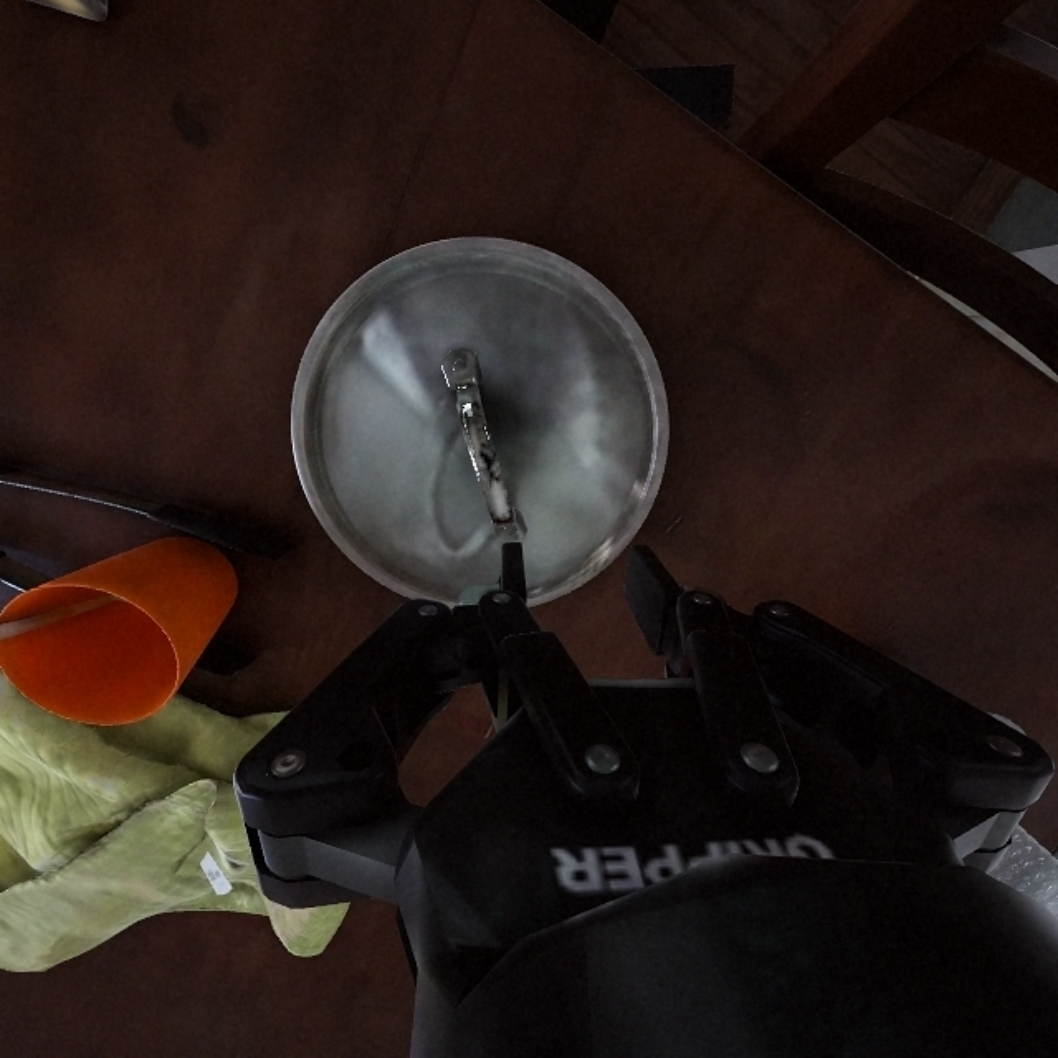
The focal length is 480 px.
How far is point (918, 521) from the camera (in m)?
0.333
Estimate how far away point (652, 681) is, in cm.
10.2
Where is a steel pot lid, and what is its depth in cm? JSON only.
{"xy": [410, 437], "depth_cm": 24.2}
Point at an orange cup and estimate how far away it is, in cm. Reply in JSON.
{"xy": [85, 660], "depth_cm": 25.1}
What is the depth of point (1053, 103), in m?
0.206
